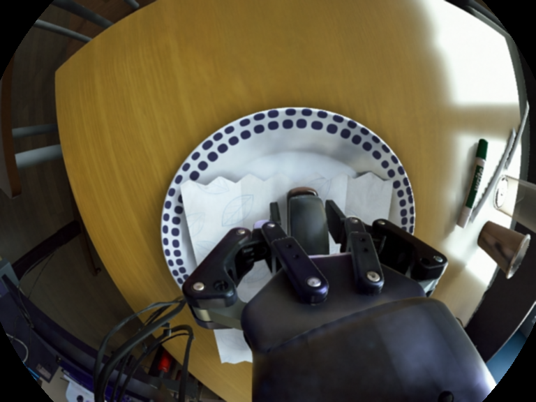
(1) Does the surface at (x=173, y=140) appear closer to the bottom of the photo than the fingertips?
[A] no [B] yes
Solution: A
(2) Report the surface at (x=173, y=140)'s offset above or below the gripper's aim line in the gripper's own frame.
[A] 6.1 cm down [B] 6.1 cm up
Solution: B
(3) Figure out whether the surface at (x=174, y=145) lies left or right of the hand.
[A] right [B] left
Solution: B
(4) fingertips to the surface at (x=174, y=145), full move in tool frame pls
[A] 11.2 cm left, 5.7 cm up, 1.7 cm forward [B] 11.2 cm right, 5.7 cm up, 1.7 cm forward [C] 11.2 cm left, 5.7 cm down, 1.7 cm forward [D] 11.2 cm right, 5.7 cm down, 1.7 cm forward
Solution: A
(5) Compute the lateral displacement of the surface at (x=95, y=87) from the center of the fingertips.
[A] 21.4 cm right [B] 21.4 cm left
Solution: B
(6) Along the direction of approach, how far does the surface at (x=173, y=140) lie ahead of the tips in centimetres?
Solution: 1.8 cm
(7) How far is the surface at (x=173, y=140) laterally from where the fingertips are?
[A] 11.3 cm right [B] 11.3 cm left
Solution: B
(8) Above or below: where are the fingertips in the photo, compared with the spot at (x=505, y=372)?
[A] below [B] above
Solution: B
